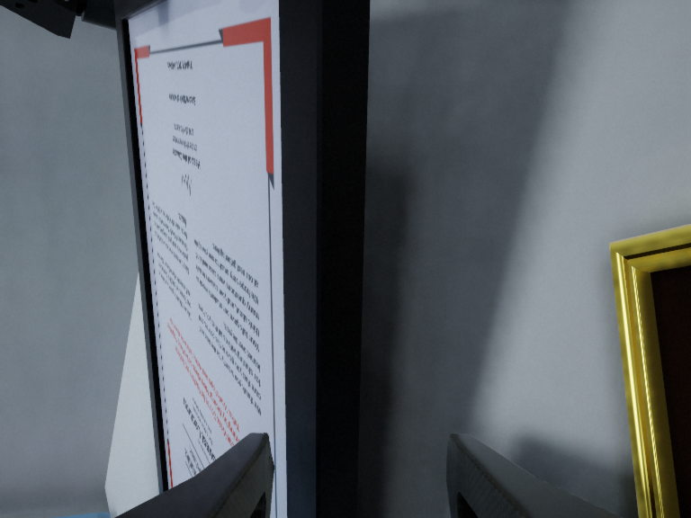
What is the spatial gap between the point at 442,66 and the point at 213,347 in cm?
13.3

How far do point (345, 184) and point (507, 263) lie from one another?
2.46 inches

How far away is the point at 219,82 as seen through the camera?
0.178 meters

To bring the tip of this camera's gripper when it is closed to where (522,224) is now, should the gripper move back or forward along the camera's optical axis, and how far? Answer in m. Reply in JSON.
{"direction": "forward", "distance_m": 0.018}

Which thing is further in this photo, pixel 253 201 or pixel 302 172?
pixel 253 201

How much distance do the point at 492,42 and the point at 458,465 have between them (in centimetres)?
12.1

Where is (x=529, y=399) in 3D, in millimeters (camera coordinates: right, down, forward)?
(47, 36, 150)

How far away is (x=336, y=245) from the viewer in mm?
123

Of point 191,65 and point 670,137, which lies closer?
point 670,137

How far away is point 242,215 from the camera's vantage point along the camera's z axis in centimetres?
17.4

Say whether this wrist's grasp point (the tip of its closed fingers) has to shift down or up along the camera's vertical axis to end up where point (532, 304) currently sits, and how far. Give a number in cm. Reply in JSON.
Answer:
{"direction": "up", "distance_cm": 3.6}

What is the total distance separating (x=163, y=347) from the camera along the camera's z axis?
0.332 meters

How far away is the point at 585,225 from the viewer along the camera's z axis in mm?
140

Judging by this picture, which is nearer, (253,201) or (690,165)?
(690,165)

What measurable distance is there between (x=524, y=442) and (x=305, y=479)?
0.057 metres

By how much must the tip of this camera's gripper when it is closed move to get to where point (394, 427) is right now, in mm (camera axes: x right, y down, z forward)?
(13, 10, 59)

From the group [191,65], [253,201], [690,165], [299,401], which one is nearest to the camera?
[690,165]

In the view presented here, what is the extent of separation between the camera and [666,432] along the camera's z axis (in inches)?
4.35

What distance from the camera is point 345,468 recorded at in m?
0.141

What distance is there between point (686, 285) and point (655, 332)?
0.011m

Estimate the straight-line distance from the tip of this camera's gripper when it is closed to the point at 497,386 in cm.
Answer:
4.5

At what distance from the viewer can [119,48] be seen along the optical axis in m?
0.315

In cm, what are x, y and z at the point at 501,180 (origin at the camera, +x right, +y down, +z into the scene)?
(4.4, -2.2, 16.6)

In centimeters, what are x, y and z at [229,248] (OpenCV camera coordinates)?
(-3.8, -0.3, 19.0)

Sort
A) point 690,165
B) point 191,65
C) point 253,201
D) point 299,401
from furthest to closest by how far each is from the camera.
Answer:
point 191,65
point 253,201
point 299,401
point 690,165

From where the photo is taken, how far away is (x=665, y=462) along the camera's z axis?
10.9 cm

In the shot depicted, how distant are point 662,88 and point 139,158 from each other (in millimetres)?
267
